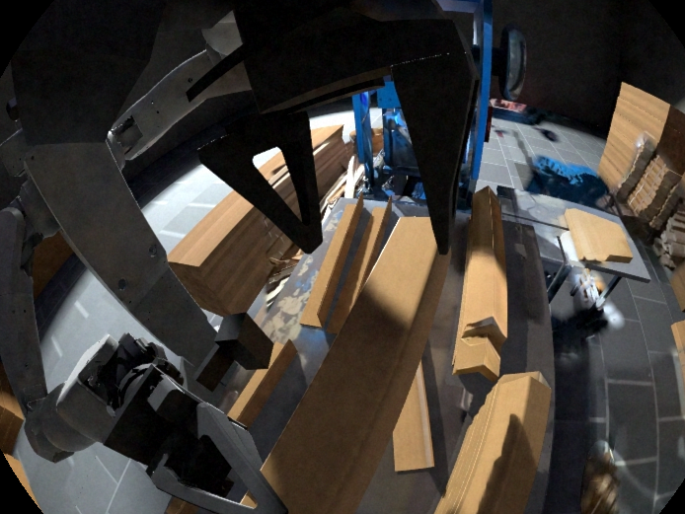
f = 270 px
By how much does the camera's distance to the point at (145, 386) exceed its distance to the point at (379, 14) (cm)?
5.9 centimeters

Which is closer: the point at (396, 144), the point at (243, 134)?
the point at (243, 134)

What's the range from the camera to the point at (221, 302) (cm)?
169.6 centimeters

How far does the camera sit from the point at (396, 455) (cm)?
30.0 centimeters

